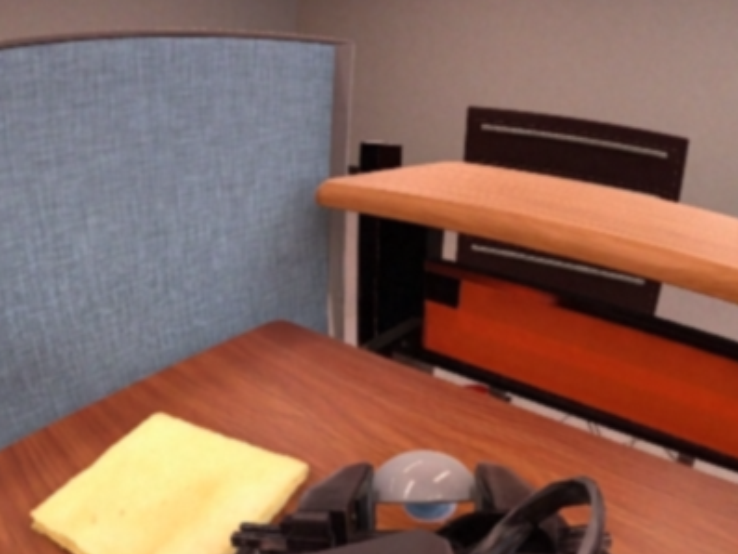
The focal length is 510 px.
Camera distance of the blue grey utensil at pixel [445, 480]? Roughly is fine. 14 centimetres
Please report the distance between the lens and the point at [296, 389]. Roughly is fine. 32 centimetres
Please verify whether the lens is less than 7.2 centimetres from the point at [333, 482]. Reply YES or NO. NO
